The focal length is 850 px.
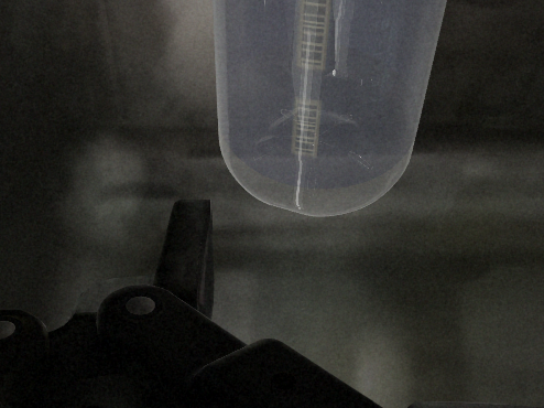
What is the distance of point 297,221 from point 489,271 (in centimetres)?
8.5

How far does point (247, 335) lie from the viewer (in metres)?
0.343

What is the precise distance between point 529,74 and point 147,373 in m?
0.273

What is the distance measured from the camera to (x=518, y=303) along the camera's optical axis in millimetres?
356

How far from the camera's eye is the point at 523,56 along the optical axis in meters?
0.334

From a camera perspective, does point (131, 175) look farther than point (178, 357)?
Yes

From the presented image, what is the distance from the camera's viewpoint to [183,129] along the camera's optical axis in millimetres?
363

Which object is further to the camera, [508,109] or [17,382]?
[508,109]

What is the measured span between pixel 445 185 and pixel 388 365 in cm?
8.8

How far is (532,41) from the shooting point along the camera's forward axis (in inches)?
12.89

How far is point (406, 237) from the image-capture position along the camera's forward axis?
1.227 feet

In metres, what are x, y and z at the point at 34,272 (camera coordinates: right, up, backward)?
(-0.093, -0.027, -0.329)

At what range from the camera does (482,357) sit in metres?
0.340

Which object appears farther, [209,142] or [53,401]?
[209,142]

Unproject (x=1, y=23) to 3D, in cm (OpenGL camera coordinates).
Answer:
(-9.3, 6.2, -28.6)

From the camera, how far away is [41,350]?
0.109 meters

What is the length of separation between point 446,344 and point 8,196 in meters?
0.180
